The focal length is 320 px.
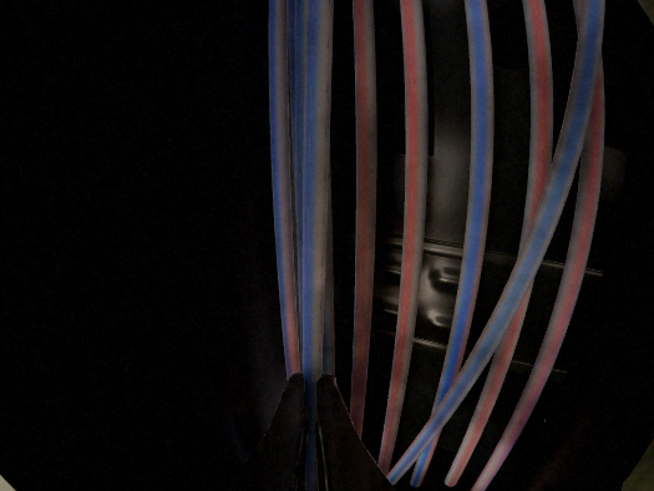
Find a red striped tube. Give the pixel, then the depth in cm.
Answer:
(583, 197), 5.6 cm

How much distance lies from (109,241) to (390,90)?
78 millimetres

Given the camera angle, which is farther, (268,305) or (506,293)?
(268,305)

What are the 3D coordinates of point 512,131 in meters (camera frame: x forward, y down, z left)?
(0.066, -0.028, -0.045)

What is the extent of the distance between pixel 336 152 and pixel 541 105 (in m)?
0.066

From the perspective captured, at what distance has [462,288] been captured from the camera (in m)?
0.079

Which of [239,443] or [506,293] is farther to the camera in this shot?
[239,443]

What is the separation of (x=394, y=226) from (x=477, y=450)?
0.303 feet

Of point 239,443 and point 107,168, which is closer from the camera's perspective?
point 107,168

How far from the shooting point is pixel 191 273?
0.072 meters

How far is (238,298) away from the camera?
9.1 cm

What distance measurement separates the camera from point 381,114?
0.273ft

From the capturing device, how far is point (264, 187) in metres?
0.099

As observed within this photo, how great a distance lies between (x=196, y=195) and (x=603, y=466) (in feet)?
0.391

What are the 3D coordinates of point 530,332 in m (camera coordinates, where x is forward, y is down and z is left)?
(0.075, 0.024, -0.058)

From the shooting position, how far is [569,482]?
5.1 cm

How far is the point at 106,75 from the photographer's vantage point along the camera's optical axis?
0.043 meters

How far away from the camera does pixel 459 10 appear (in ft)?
0.202
